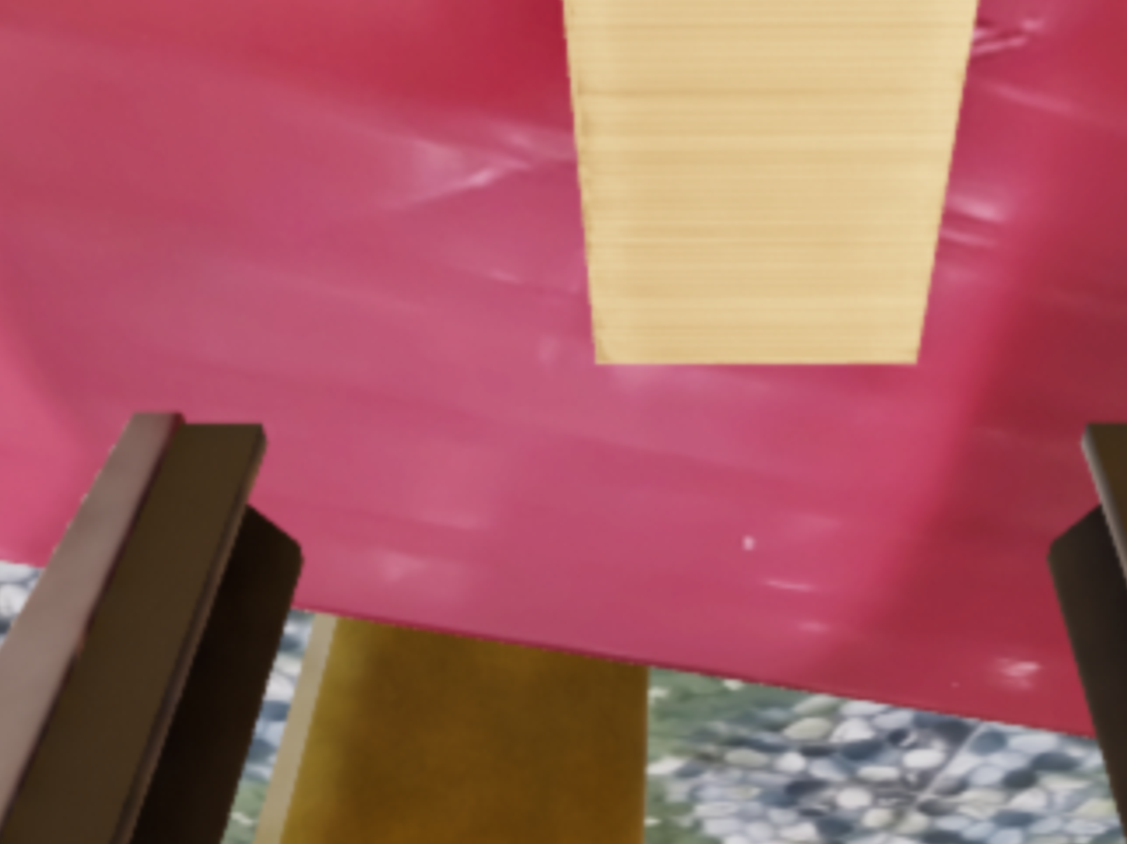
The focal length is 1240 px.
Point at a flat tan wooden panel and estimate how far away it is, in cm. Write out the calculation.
Position in the image: (708, 204)
Edge pixels: (577, 157), (952, 157)
Span in the image = 952 − 577 = 375 px
Actual span ≈ 6.5 cm
Distance = focal length × actual span ÷ span in the image = 1240 × 6.5 ÷ 375 = 21.5 cm
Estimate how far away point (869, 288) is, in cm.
23.5
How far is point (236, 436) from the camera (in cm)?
11.2
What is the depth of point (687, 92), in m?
0.207
